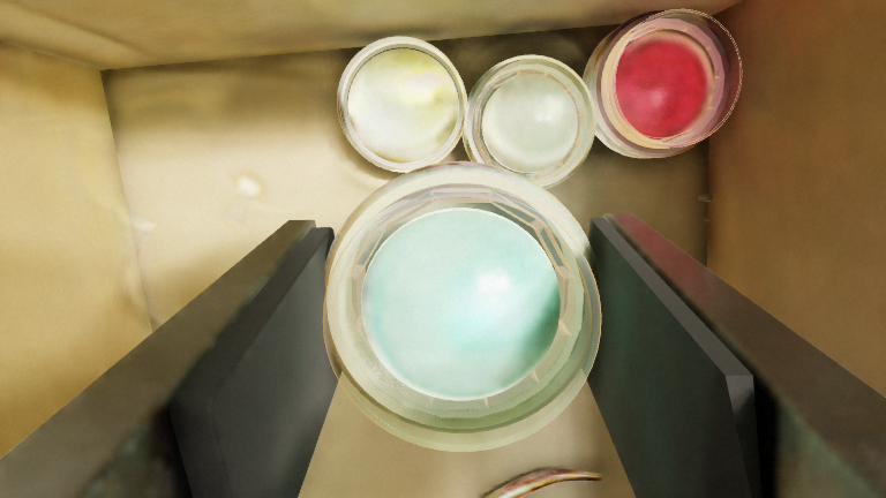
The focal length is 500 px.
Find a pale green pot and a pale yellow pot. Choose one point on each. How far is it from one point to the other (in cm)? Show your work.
Pale green pot: at (526, 137), depth ≈ 13.8 cm
Pale yellow pot: at (426, 107), depth ≈ 13.7 cm
Difference in the image plane ≈ 2.9 cm
Depth difference = 13.8 - 13.7 = 0.1 cm
Distance = √(difference in the image plane² + depth difference²) = √(2.9² + 0.1²) = 2.9 cm
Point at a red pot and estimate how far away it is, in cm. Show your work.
Pixel: (674, 61)
Opposite edges: (601, 78), (741, 78)
Apparent size = 741 - 601 = 140 px
Actual size ≈ 3.7 cm
Depth = focal length · actual size / apparent size = 500 · 3.7 / 140 = 13.2 cm
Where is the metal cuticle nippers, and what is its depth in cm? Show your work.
Pixel: (557, 476)
Opposite edges: (493, 491), (591, 471)
Apparent size = √((591 - 493)² + (491 - 471)²) = 100 px
Actual size ≈ 3.5 cm
Depth = focal length · actual size / apparent size = 500 · 3.5 / 100 = 17.5 cm
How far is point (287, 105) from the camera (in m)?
0.154
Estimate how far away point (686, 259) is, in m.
0.056
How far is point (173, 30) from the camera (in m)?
0.119
